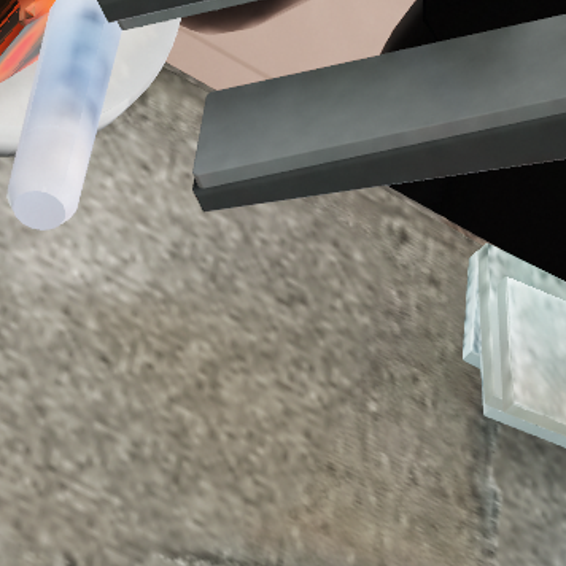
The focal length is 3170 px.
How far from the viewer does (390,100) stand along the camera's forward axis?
0.491 m

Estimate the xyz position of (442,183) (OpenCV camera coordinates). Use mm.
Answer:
(87, -54, 1736)

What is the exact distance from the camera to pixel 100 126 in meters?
0.746

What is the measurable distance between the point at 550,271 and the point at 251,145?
48.53 inches

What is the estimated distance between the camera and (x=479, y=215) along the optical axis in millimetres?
1732

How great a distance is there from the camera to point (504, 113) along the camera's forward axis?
0.480m

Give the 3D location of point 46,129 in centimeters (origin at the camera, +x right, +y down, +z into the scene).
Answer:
(-3.6, -2.3, 48.1)

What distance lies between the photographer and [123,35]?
2.485ft

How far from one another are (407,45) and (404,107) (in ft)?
4.004

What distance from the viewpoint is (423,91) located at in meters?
0.490

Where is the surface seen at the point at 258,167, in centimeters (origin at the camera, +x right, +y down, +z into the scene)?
(-0.4, -1.8, 49.2)

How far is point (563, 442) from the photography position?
30.26 inches

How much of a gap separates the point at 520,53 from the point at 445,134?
18mm

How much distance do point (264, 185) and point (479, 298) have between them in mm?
290

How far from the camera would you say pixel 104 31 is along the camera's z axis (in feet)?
1.641

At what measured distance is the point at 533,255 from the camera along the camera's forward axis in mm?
1721
